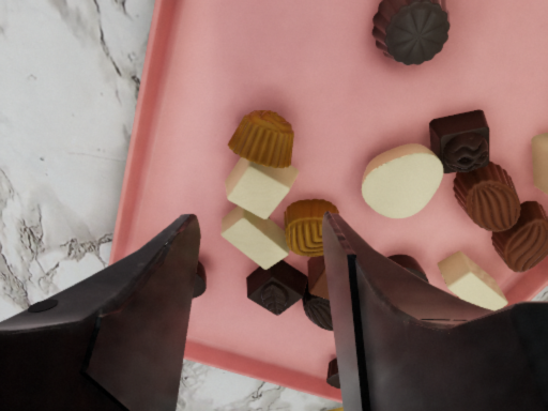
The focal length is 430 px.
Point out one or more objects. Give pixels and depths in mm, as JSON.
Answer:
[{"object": "dark square chocolate", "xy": [470, 147], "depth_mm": 175}, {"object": "white oval chocolate", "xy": [386, 192], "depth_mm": 196}, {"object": "light brown chocolate", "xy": [259, 142], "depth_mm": 178}, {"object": "dark round chocolate", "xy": [398, 26], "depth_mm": 153}]

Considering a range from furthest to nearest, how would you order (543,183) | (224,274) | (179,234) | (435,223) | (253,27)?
1. (224,274)
2. (435,223)
3. (543,183)
4. (253,27)
5. (179,234)

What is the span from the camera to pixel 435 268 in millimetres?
241

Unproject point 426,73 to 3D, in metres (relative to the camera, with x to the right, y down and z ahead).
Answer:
(0.063, -0.055, 0.179)

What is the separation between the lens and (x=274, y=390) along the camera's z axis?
1.087 feet

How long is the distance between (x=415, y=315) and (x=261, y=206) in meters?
0.14

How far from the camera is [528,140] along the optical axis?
0.19 meters

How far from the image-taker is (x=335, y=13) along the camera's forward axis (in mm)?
168

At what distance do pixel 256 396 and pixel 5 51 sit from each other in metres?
0.28

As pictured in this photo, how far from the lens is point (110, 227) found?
24.7 cm

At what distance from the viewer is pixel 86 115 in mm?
207

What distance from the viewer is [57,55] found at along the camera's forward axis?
0.625 feet

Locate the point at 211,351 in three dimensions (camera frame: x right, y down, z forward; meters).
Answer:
(-0.043, 0.100, 0.295)

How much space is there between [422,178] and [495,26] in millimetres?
65

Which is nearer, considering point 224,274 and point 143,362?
point 143,362

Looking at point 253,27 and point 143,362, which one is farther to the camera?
point 253,27

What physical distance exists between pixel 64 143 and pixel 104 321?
17.0cm

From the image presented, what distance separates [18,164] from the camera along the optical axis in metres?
0.23
